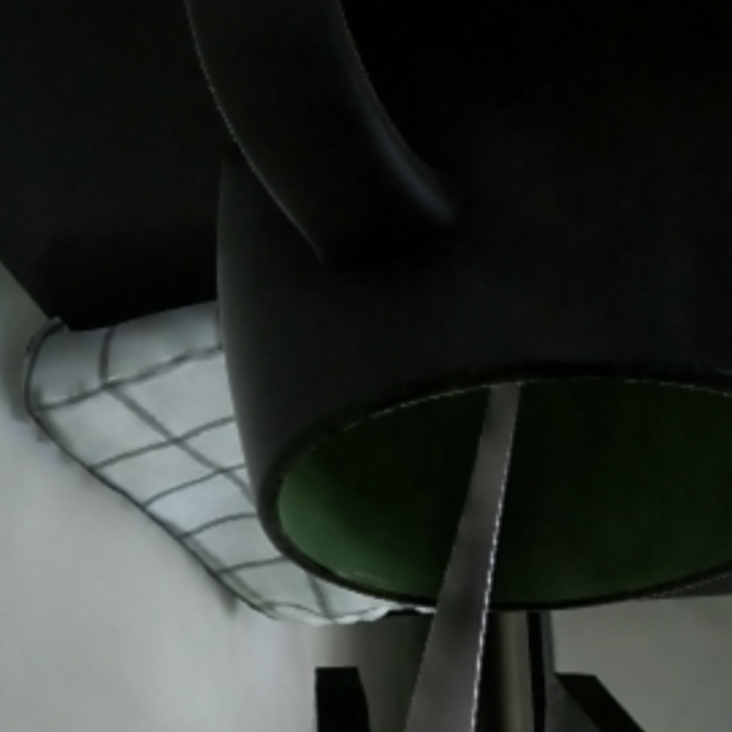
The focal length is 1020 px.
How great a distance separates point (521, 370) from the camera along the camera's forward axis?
0.12 meters

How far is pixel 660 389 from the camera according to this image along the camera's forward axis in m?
0.21

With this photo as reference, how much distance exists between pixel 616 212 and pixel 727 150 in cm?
1.7

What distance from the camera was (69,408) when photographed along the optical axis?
0.28 m

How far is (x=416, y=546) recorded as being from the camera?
19.8 centimetres

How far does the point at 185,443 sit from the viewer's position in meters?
0.32

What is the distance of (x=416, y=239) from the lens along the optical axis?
0.13m

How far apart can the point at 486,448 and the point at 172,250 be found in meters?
0.12

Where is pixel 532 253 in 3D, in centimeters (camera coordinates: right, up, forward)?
(1.9, 1.3, 12.7)

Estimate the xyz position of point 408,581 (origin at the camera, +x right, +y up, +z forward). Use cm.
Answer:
(0.8, -4.1, 19.1)

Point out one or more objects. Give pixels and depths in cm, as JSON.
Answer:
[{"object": "metal spoon", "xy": [456, 633], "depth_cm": 18.8}, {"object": "mug", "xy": [530, 177], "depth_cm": 13.1}]

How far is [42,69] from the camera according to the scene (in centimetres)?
22.5

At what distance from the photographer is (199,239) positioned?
272 mm
